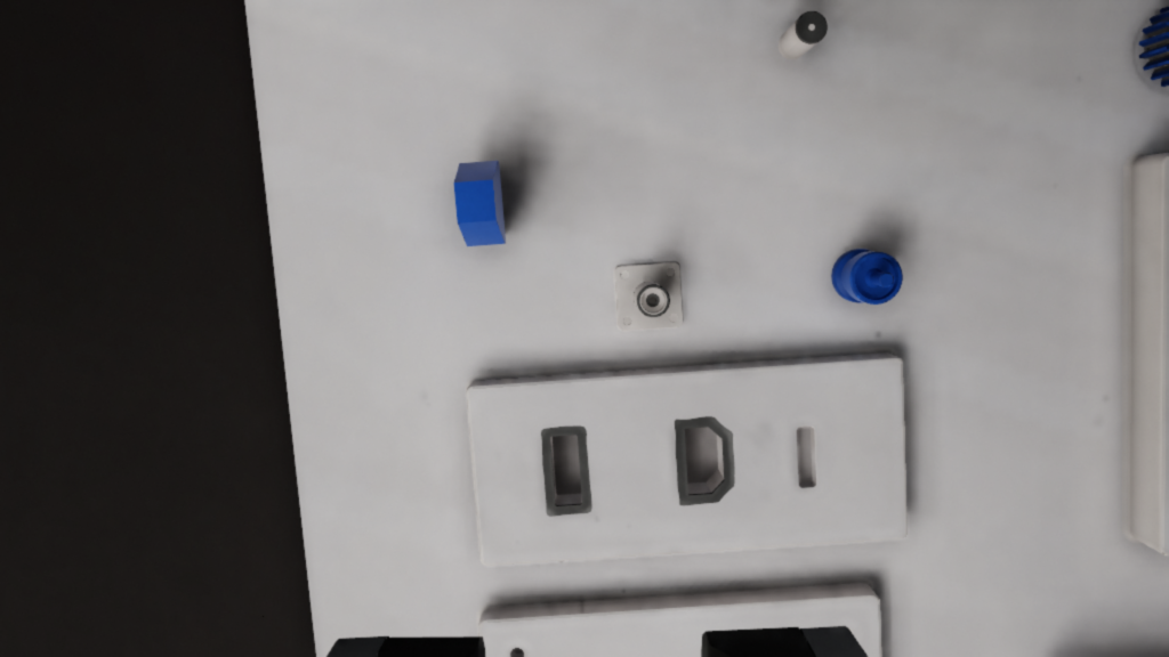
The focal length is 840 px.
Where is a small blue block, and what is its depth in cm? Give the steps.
Location: (482, 176)
Opposite edges: (475, 162), (482, 245)
Size in the image = √((482 − 475)² + (245 − 162)²) = 83 px
Physical size ≈ 2.1 cm
Distance = focal length × physical size / size in the image = 840 × 2.1 / 83 = 21.3 cm
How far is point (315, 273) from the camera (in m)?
0.228
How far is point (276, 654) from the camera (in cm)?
24.6
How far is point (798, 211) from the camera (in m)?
0.226
